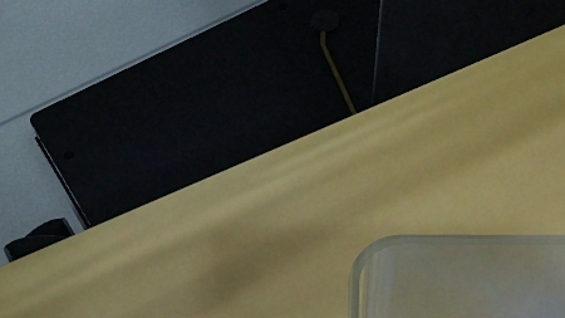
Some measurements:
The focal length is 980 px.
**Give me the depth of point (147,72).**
96.3cm

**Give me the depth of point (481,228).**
34.0cm

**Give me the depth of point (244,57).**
96.9cm

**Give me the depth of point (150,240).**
34.2cm

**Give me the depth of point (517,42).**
48.0cm

